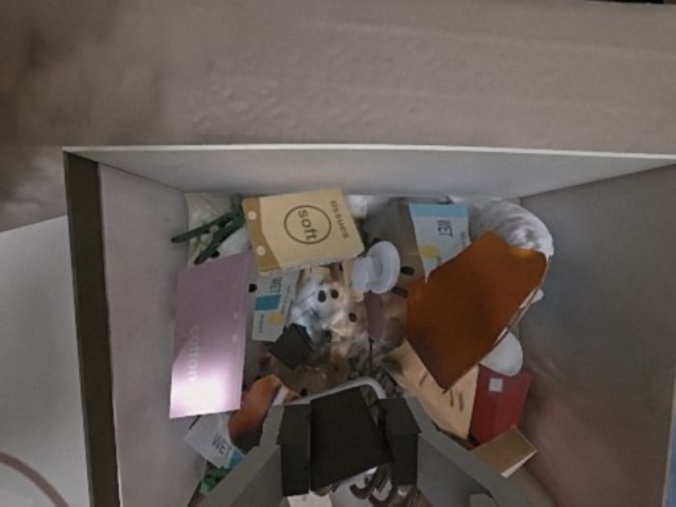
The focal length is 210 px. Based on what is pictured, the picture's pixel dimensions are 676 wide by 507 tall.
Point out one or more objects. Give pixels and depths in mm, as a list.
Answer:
- orange brown curved sheet [457,334]: 145 mm
- yellow pocket tissue pack [332,238]: 151 mm
- pink packet [206,382]: 147 mm

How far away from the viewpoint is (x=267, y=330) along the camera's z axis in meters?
0.166

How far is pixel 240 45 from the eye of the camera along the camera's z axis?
0.221 metres

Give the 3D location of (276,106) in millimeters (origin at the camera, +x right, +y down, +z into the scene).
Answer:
(-64, -153, 221)

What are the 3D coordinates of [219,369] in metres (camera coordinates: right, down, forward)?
(-0.083, 0.081, 0.149)

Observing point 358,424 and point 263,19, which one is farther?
point 263,19

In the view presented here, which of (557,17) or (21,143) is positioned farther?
(557,17)

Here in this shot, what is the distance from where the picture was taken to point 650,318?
0.420 ft

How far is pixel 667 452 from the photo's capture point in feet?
0.400

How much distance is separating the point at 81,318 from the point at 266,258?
8.9cm

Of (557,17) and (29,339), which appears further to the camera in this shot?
(557,17)

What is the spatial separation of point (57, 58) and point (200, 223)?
9.37 inches

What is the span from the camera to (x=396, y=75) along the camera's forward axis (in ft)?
0.753

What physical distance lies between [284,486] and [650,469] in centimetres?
22.3

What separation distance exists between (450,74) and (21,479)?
61.2 cm

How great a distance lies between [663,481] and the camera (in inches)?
4.86

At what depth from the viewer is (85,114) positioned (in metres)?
0.210

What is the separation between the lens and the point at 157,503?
5.72 inches
